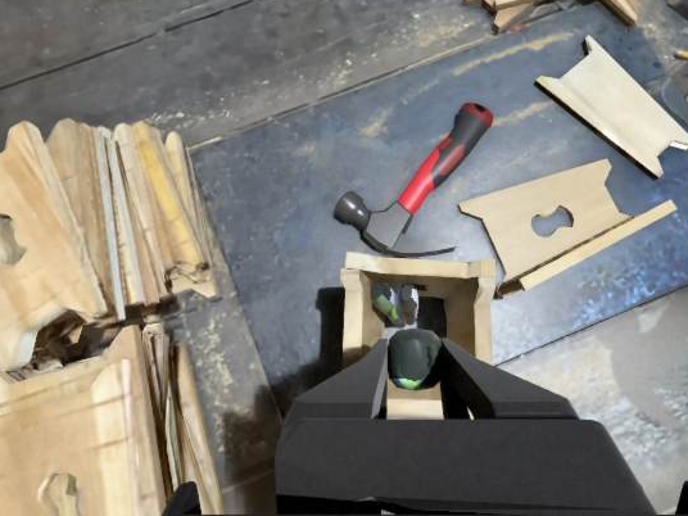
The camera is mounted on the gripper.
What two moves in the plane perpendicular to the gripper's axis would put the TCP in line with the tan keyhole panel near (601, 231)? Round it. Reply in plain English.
Shift 20 cm to the right and 5 cm down.
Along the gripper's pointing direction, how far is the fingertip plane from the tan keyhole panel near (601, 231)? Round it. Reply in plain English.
Still 27 cm.
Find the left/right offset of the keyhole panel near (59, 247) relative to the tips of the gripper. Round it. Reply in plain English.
About 24 cm to the left.
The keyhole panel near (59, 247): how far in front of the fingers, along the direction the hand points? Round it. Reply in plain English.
15 cm from the fingertips.
